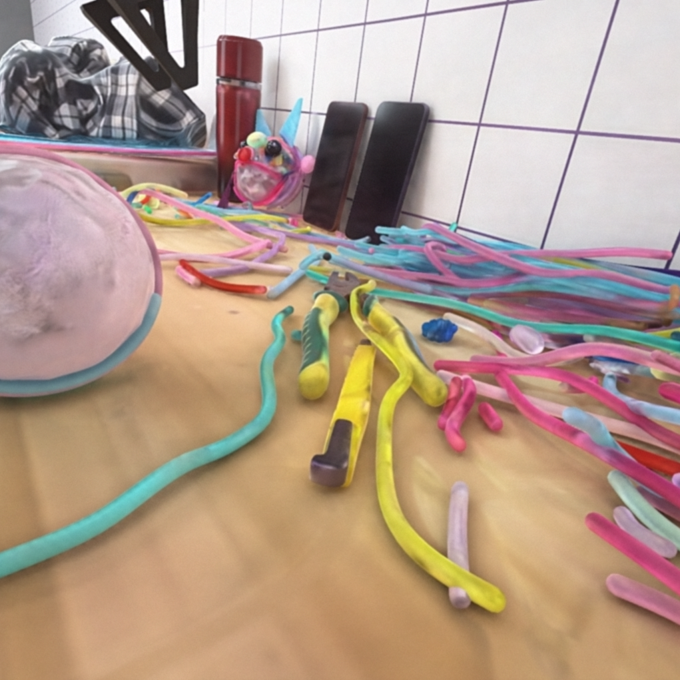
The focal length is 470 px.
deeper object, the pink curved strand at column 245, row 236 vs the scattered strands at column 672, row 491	the pink curved strand
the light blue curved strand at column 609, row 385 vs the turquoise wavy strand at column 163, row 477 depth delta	109 mm
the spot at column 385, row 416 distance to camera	205 mm
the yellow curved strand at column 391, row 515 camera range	159 mm
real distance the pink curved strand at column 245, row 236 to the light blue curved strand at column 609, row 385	371 mm
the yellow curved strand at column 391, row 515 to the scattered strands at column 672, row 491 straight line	110 mm
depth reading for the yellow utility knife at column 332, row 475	169 mm
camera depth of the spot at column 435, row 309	375 mm
